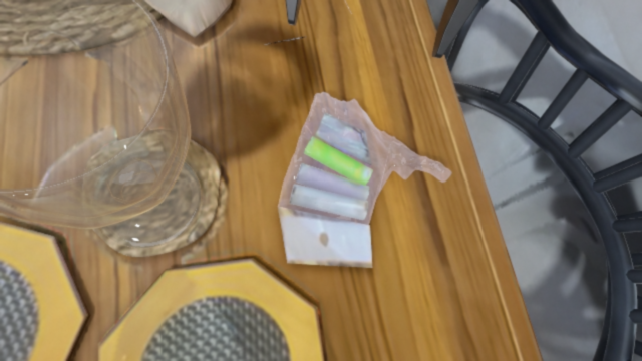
How far back from the lens is the small round coaster at 210,181?
approximately 275 millimeters
What's the camera depth reading for the point at 174,261?
approximately 258 millimeters
Now find how far the small round coaster at 210,181 is from the translucent pink bag at 333,178.
approximately 90 millimeters
How far off is the translucent pink bag at 333,178 from whoever took this picture?
approximately 273 millimeters
Can you tell how far the point at 97,259 is from the camera?
approximately 250 millimeters
Tell me whether the point at 233,261 is closer to the camera than the point at 412,129. Write 1 for yes and 0 for no.
1
